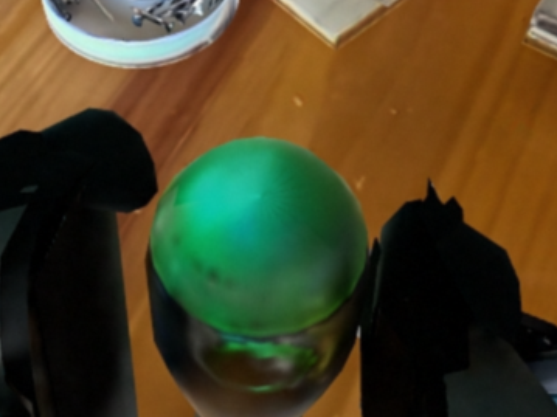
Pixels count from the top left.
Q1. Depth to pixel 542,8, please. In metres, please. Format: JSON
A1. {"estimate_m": 0.396}

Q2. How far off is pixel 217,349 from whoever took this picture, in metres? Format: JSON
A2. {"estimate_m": 0.102}

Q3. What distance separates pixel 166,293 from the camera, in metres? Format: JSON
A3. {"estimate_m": 0.102}

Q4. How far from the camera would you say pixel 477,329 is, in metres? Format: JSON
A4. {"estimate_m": 0.108}

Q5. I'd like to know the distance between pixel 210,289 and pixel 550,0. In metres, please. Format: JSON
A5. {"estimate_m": 0.337}

